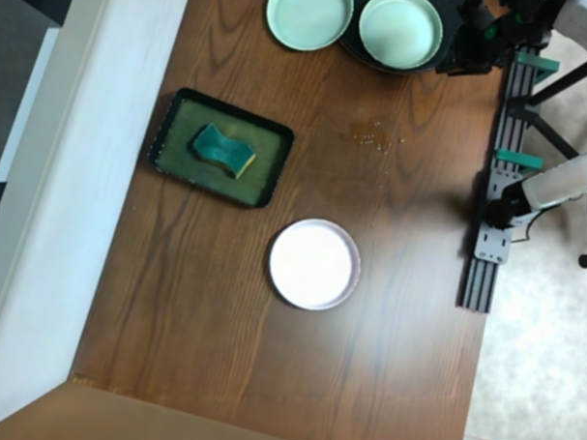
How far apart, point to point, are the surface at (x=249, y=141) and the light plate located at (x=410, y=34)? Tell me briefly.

I'd say 17.5 in.

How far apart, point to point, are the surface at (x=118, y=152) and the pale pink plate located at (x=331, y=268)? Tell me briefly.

I'd say 19.0 in.

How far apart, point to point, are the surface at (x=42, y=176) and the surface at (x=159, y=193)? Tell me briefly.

I'd say 15.2 in.

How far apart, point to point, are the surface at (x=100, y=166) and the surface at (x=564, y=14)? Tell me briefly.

I'd say 28.6 in.

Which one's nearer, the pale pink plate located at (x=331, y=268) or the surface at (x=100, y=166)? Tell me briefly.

The surface at (x=100, y=166), it seems.

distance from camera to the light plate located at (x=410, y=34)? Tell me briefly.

It's about 40.8 in away.

